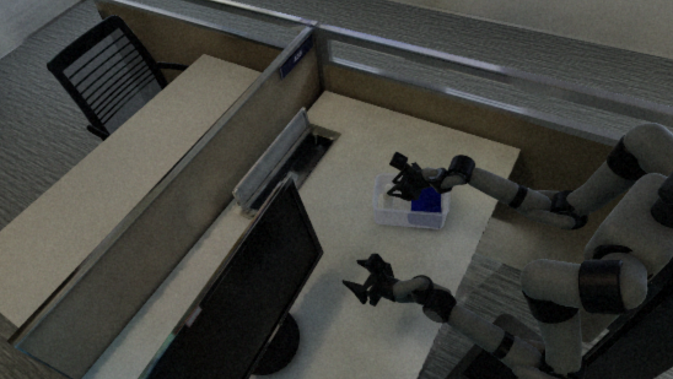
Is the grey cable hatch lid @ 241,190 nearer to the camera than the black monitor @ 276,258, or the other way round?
The black monitor sits closer.
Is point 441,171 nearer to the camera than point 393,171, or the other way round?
Point 441,171 sits closer.
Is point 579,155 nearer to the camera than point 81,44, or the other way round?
Point 579,155 sits closer.
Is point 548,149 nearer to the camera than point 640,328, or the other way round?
Point 640,328 sits closer.
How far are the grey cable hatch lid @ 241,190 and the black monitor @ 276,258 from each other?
They're about 0.48 meters apart.
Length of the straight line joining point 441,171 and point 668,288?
The distance is about 0.56 meters.
